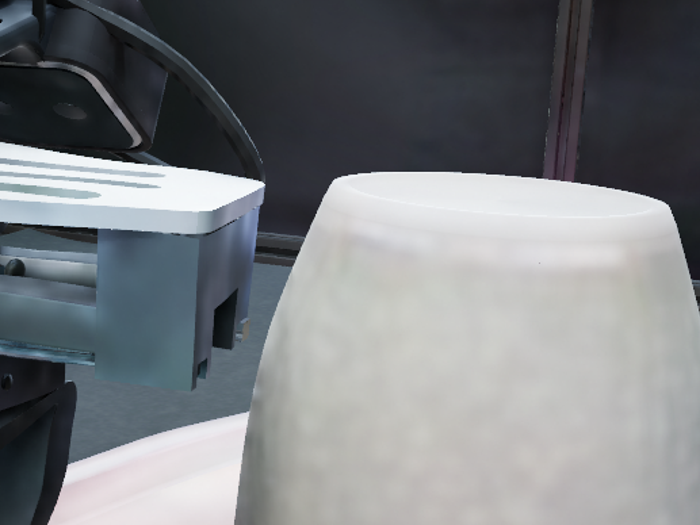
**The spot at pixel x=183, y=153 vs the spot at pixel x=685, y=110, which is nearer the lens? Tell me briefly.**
Closer: the spot at pixel x=685, y=110

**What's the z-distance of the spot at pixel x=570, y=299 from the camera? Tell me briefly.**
It's roughly 20.0 cm from the lens.

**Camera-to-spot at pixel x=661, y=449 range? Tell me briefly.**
Roughly 20.5 cm from the viewpoint.

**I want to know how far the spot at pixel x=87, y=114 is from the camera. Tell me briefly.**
23.8 cm or so.

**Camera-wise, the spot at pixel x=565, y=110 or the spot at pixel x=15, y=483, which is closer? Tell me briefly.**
It's the spot at pixel x=15, y=483.

